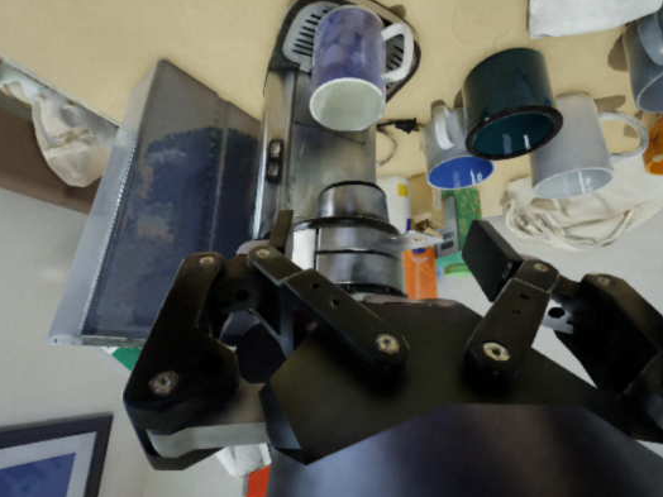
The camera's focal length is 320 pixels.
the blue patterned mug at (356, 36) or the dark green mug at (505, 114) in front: The blue patterned mug.
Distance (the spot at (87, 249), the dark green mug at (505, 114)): 497 mm.
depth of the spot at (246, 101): 483 mm.
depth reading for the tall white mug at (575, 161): 421 mm.
